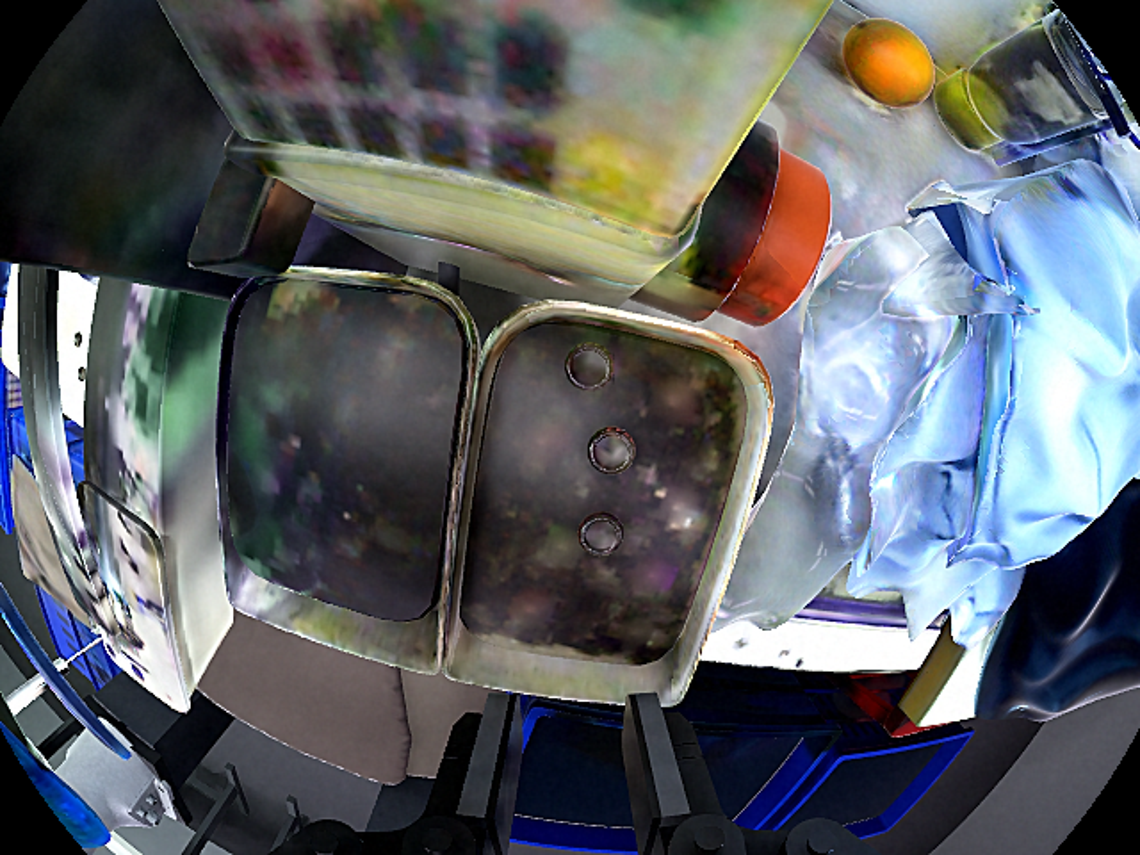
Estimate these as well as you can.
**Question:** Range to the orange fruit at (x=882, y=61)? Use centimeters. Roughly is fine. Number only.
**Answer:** 16

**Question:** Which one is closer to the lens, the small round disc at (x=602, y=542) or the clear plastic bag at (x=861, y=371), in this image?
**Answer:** small round disc

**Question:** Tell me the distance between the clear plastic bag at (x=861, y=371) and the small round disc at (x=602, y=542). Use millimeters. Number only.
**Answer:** 152

